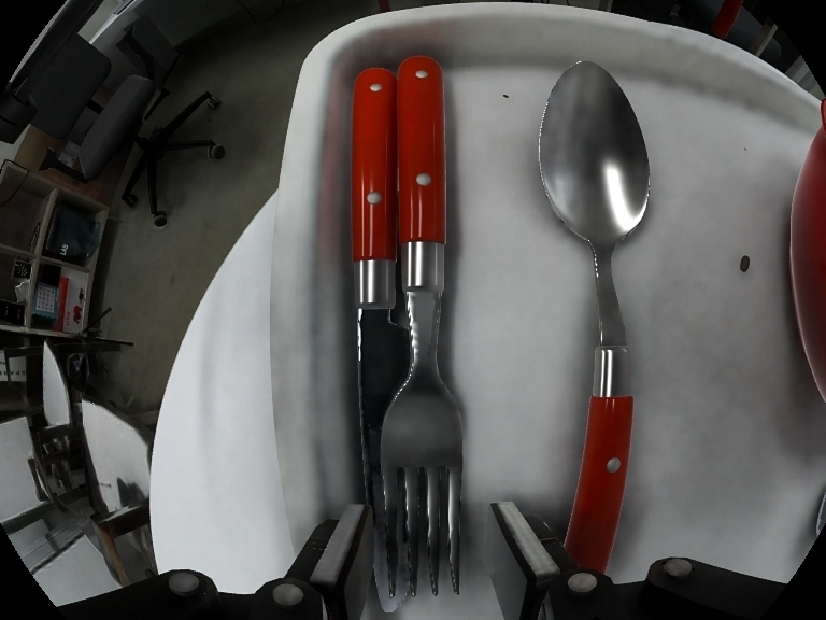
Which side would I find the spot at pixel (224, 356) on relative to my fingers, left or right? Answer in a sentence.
To grasp the spot at pixel (224, 356), the jaws have to slide left.

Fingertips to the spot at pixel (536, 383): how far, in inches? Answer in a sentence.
The separation between the fingertips and the spot at pixel (536, 383) measures 2 inches.

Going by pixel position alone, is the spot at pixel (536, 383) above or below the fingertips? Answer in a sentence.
In the image, the spot at pixel (536, 383) is above the fingertips.

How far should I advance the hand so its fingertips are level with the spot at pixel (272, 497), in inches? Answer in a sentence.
In the gripper's forward direction, the gap from the tips to the spot at pixel (272, 497) measures 1 inch.

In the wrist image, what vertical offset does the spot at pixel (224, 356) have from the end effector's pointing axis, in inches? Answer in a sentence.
Relative to where the jaws point in the wrist view, the spot at pixel (224, 356) is 2 inches up.

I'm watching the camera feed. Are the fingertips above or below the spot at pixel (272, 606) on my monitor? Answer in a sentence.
The fingertips appear above the spot at pixel (272, 606) in the image.

